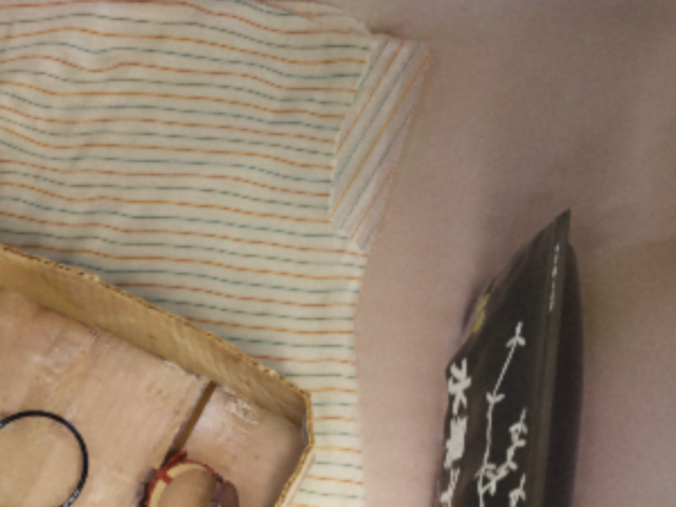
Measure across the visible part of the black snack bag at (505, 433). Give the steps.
True size ≈ 8.3 cm
Opposite edges: (442, 430), (580, 438)
Size in pixels = √((580 − 442)² + (438 − 430)²) = 138 px
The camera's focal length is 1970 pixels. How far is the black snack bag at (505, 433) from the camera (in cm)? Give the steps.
Distance = focal length × true size ÷ size in pixels = 1970 × 8.3 ÷ 138 = 118.5 cm
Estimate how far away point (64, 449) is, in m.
1.192
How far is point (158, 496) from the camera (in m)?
1.176
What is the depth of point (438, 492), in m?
1.149
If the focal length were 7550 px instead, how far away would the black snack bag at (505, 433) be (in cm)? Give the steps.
Distance = focal length × true size ÷ size in pixels = 7550 × 8.3 ÷ 138 = 454.1 cm
